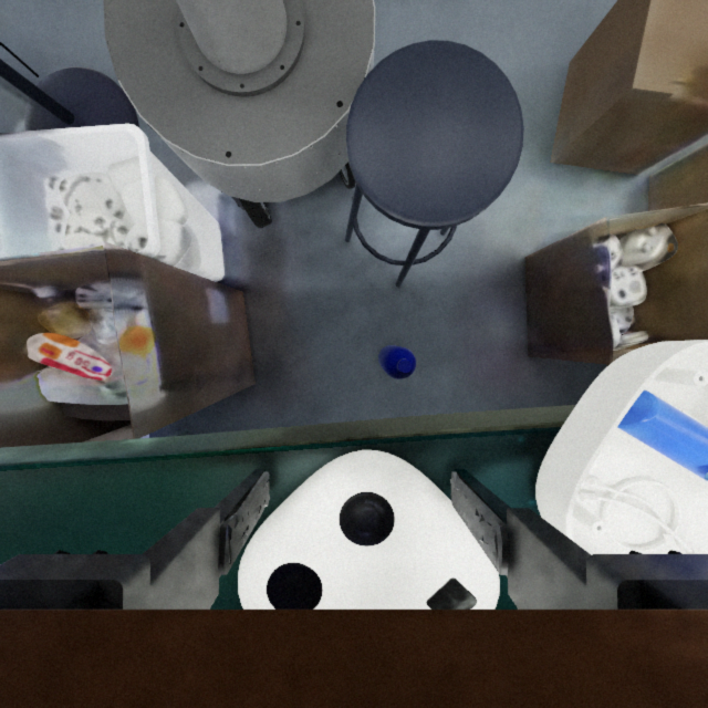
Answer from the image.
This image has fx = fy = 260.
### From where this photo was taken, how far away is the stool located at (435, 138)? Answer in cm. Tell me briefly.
Approximately 42.5 centimetres.

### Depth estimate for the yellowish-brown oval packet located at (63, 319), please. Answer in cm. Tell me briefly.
I'd say 50.2 centimetres.

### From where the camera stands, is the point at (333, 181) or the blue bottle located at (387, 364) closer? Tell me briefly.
The blue bottle located at (387, 364) is closer to the camera.

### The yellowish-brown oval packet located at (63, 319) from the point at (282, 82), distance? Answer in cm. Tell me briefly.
About 64.1 centimetres apart.

